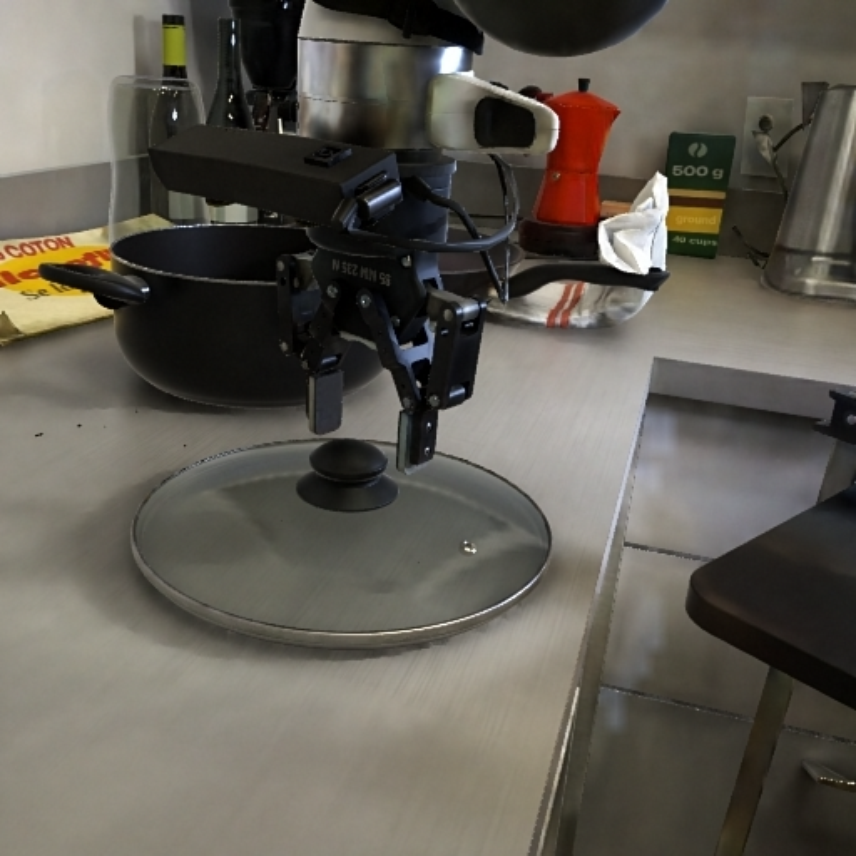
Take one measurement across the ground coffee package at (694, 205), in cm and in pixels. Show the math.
True size ≈ 18.6 cm
Edges: (688, 255), (703, 132)
Size in the image = √((703 − 688)² + (255 − 132)²) = 124 px
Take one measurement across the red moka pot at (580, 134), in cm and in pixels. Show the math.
True size ≈ 19.0 cm
Edges: (568, 92), (582, 225)
Size in the image = √((582 − 568)² + (225 − 92)²) = 134 px
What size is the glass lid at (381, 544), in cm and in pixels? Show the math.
True size ≈ 23.7 cm
Edges: (132, 544), (551, 544)
Size in the image = 551 − 132 = 419 px
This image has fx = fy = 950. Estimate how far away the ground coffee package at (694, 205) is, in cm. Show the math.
Depth = focal length × true size ÷ size in the image = 950 × 18.6 ÷ 124 = 142.5 cm
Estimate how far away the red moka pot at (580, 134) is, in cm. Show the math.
Depth = focal length × true size ÷ size in the image = 950 × 19.0 ÷ 134 = 134.7 cm
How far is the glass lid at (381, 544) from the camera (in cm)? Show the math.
Depth = focal length × true size ÷ size in the image = 950 × 23.7 ÷ 419 = 53.7 cm
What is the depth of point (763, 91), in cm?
145.8
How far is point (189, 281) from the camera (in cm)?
69.9
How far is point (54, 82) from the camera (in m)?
1.229
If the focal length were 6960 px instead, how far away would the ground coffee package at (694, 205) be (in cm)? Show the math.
Depth = focal length × true size ÷ size in the image = 6960 × 18.6 ÷ 124 = 1044.0 cm
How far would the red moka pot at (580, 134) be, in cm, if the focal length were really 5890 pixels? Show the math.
Depth = focal length × true size ÷ size in the image = 5890 × 19.0 ÷ 134 = 835.1 cm
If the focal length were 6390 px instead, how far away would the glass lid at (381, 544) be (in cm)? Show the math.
Depth = focal length × true size ÷ size in the image = 6390 × 23.7 ÷ 419 = 361.4 cm
